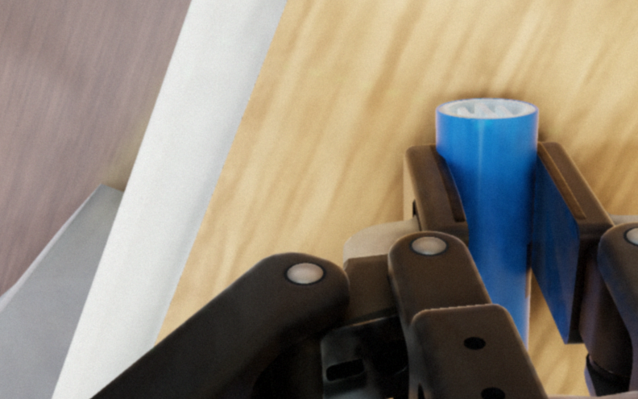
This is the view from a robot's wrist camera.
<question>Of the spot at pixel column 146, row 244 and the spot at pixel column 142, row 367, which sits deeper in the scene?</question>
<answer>spot at pixel column 146, row 244</answer>
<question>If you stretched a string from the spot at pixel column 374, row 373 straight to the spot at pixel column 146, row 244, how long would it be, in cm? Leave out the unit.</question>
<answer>8.1</answer>
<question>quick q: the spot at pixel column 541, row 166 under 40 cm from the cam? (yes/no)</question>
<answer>yes</answer>
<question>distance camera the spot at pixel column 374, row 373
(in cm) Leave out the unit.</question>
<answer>12.3</answer>
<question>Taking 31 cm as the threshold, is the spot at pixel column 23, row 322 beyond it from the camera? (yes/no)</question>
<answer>yes</answer>
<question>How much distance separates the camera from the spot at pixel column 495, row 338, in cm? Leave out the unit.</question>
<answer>9.6</answer>
